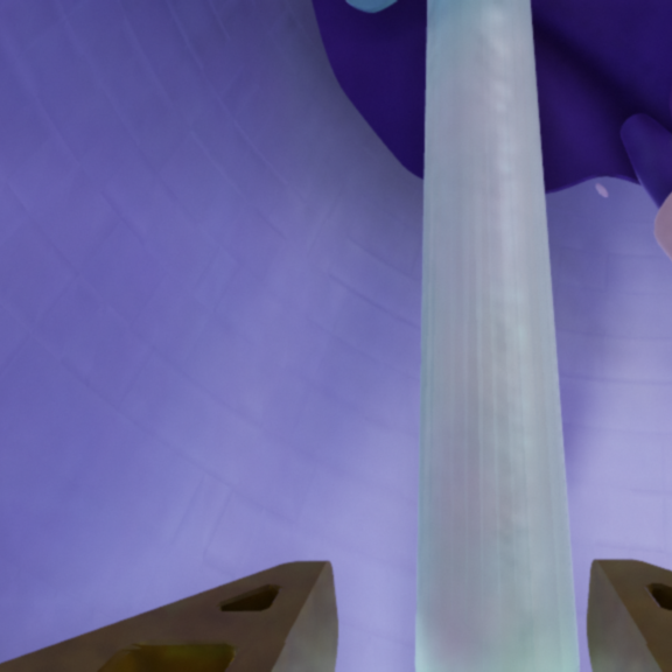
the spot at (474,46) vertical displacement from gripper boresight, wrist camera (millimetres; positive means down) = -58
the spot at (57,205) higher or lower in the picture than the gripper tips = higher
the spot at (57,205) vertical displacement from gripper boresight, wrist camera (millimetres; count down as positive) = -38
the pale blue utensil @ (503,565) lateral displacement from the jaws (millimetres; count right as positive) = +6
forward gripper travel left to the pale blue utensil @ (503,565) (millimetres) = 7
